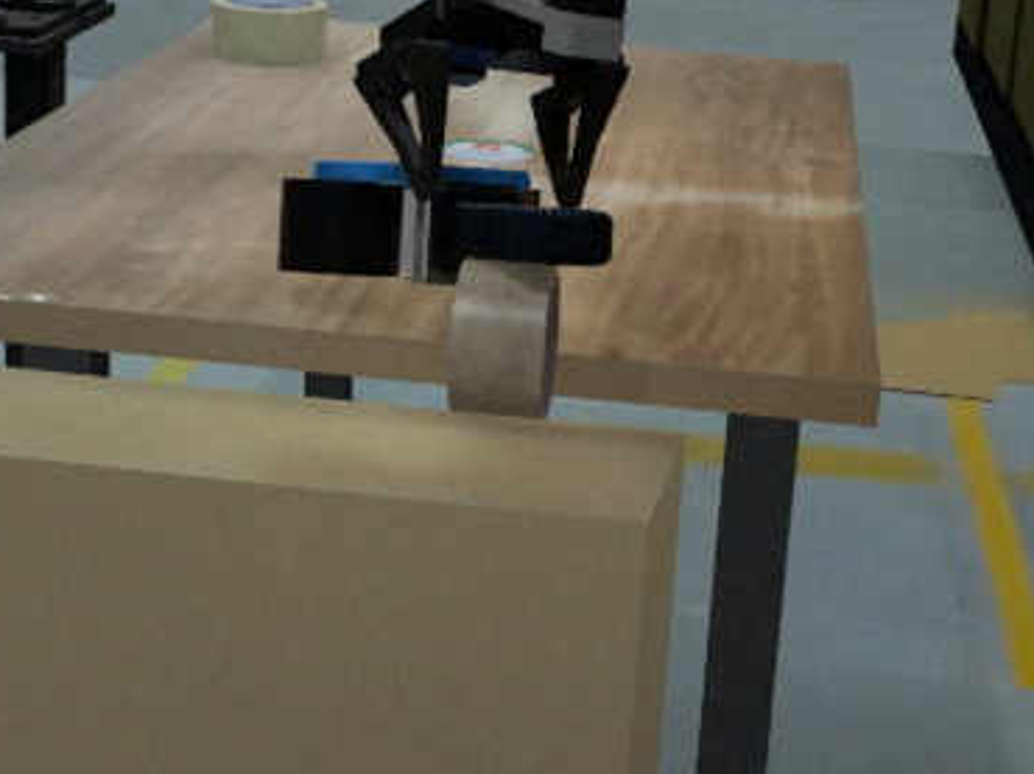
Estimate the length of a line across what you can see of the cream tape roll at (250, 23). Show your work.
Actual size ≈ 9.7 cm
Edges: (213, 29), (326, 29)
Size in pixels = 326 − 213 = 113 px
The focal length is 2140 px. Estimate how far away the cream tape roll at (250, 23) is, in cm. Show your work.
Distance = focal length × actual size / size in pixels = 2140 × 9.7 / 113 = 183.7 cm
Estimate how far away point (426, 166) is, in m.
1.09
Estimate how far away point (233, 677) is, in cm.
102.2
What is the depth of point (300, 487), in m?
0.99
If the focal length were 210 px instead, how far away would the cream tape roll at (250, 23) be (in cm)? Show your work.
Distance = focal length × actual size / size in pixels = 210 × 9.7 / 113 = 18.0 cm
